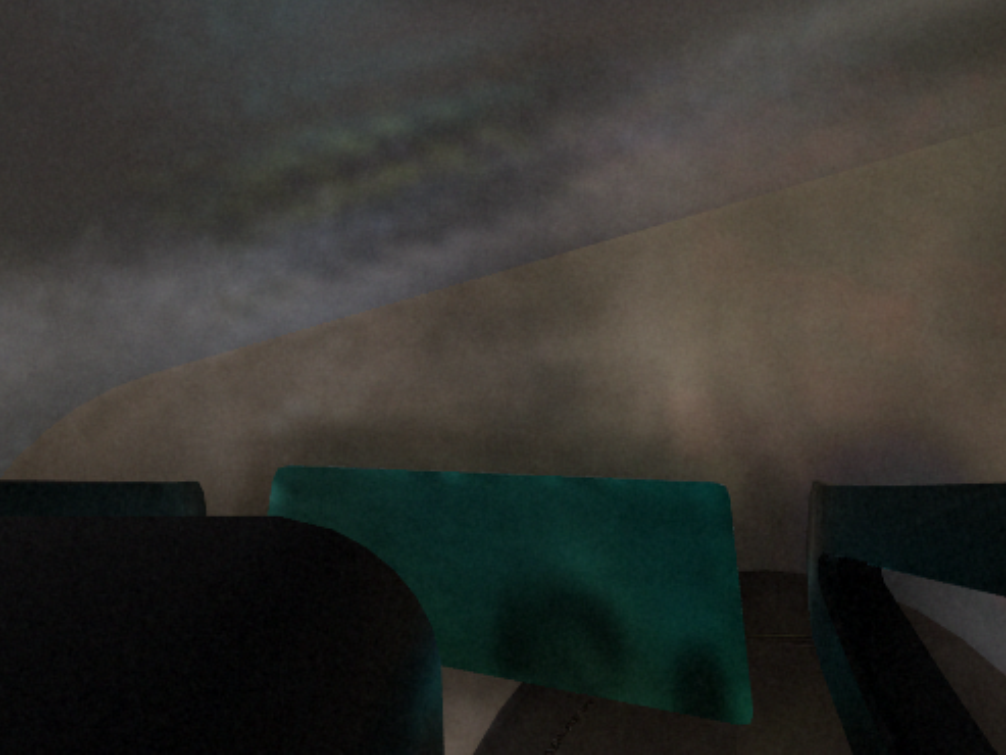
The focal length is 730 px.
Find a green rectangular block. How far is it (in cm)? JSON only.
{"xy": [527, 558], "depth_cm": 10.3}
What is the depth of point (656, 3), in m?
0.111
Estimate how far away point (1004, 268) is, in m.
0.124
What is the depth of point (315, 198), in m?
0.118
